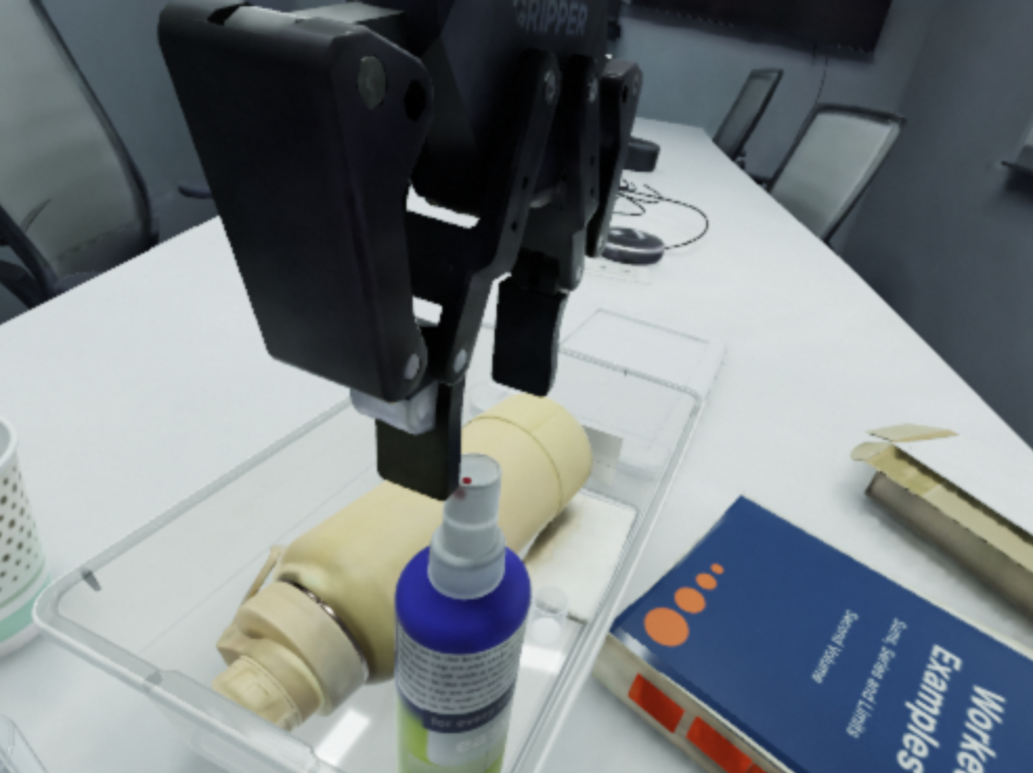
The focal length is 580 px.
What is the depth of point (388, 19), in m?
0.087
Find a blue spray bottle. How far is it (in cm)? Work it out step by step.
Location: (438, 717)
Opposite edges: (394, 687), (515, 691)
Span in pixels = sqrt((515 - 394)^2 + (691 - 687)^2) = 121 px
Actual span: about 4.7 cm
Distance = focal length * actual span / span in pixels = 580 * 4.7 / 121 = 22.5 cm
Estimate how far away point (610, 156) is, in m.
0.182
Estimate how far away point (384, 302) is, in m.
0.094
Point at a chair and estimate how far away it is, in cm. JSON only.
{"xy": [828, 191], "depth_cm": 173.2}
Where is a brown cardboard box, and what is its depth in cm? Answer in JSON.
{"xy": [937, 505], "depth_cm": 46.1}
